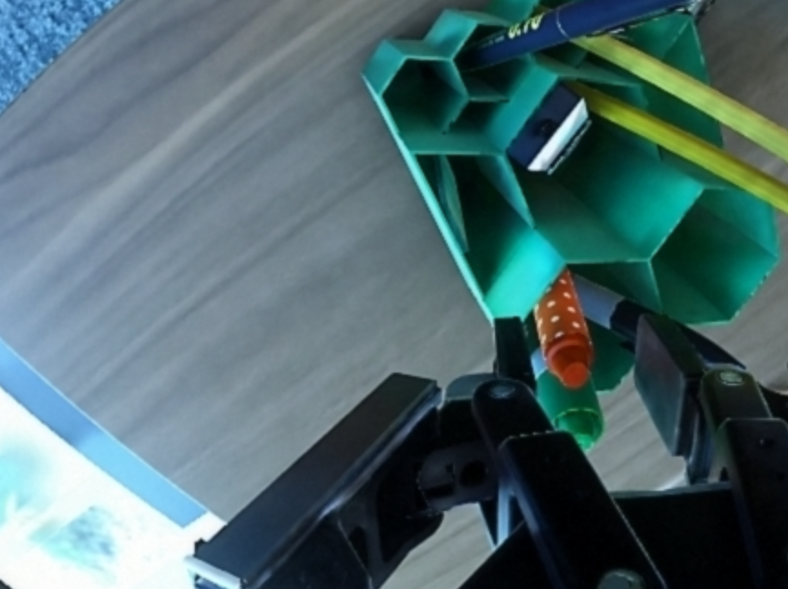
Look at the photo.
left or right from the fingertips to pixel (290, 55)	Left.
the small block at pixel (550, 149) z-depth	19.1 cm.
TCP to the orange polka-dot marker at pixel (559, 322) along tool axis	1.5 cm.
